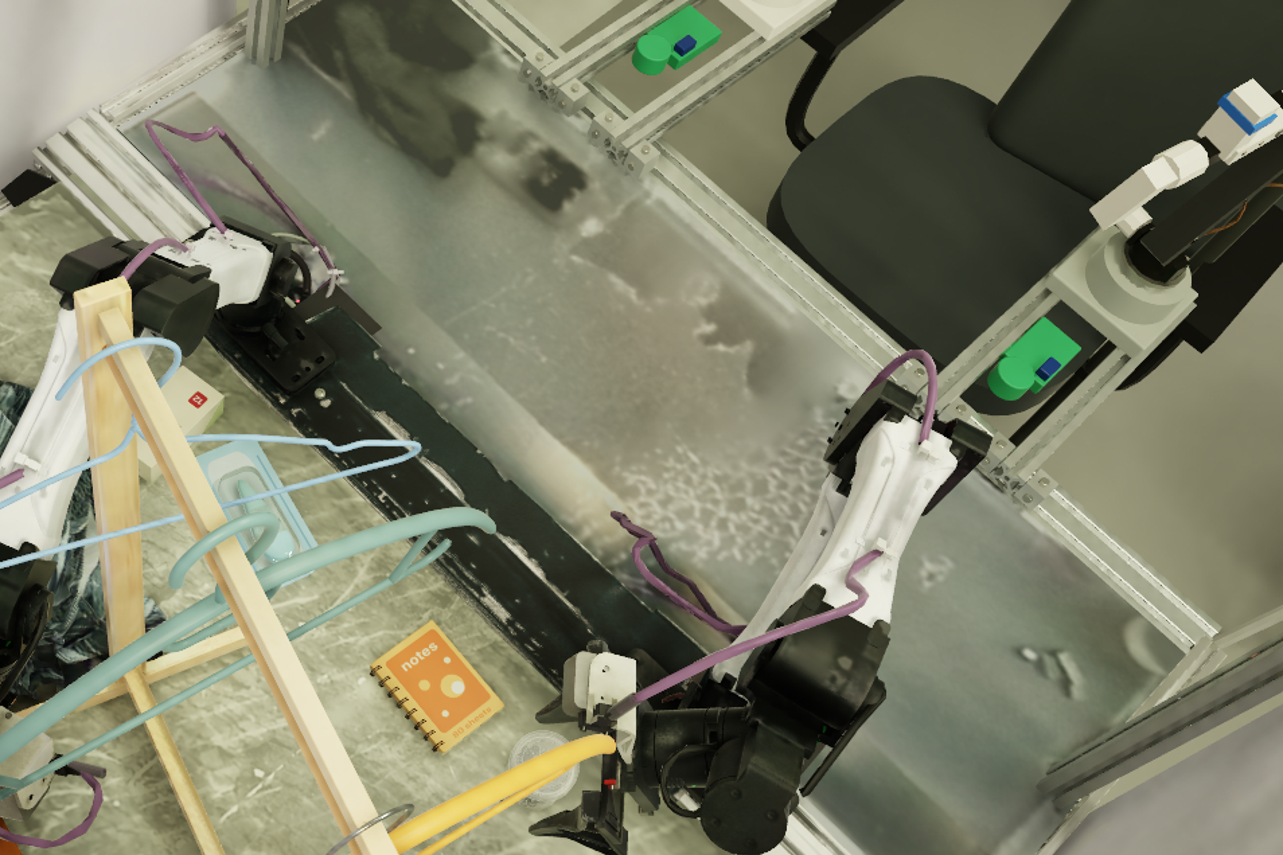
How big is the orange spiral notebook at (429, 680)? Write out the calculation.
Real size ≈ 10.3 cm
Endpoints: (399, 644), (472, 732)
Size in the image = √((472 - 399)² + (732 - 644)²) = 114 px
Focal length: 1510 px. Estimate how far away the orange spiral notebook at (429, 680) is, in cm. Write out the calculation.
Distance = focal length × real size / size in the image = 1510 × 10.3 / 114 = 136.4 cm
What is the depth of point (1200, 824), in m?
1.107
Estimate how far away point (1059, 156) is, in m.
2.128
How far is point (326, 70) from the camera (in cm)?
169.2
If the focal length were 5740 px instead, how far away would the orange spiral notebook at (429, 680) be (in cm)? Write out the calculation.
Distance = focal length × real size / size in the image = 5740 × 10.3 / 114 = 518.6 cm
